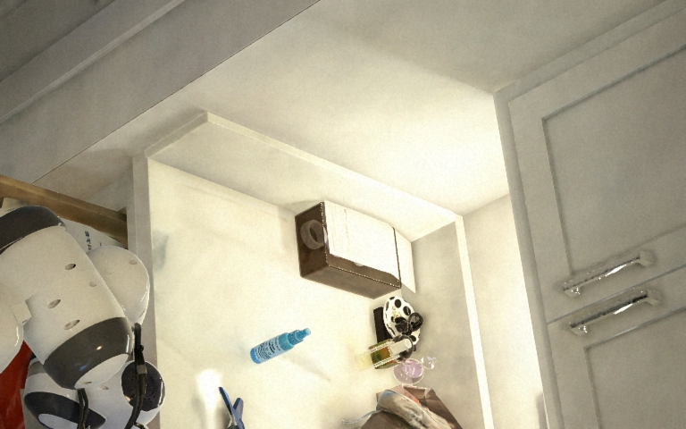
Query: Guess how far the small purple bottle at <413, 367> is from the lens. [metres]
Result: 2.97 m
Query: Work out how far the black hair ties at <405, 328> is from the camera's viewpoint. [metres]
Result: 2.98 m
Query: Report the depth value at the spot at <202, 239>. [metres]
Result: 2.74 m
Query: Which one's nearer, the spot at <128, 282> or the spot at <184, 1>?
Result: the spot at <128, 282>
